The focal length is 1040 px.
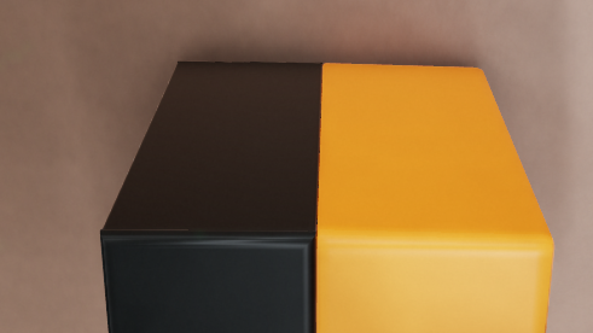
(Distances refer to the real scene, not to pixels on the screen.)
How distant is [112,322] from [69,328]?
0.324ft

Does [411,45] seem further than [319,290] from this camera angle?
Yes

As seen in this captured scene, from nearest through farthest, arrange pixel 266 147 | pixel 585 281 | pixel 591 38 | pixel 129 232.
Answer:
pixel 129 232
pixel 266 147
pixel 591 38
pixel 585 281

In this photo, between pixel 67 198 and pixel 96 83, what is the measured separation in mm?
28

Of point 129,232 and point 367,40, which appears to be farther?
point 367,40

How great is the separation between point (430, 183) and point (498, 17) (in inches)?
2.54

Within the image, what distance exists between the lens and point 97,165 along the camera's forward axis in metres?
0.227

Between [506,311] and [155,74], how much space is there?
0.100 meters

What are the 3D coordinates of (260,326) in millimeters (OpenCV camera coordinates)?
(-5, 23, 149)

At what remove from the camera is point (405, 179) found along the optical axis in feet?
0.527

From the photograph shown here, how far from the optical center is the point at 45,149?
22.6 centimetres

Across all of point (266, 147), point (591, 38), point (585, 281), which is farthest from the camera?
point (585, 281)

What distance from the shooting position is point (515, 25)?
8.30 inches

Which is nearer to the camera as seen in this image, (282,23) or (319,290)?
(319,290)

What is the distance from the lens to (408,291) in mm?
146

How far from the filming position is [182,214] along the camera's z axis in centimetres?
15.0

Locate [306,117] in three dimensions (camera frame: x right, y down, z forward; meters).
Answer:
(0.002, -0.009, 0.185)

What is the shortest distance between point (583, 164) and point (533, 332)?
83 millimetres

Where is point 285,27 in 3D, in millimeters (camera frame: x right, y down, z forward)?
(-2, -29, 213)

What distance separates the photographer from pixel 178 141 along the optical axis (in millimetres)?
175

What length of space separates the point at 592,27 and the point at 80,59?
10.6cm

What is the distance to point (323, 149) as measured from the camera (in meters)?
0.171

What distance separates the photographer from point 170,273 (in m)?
0.146
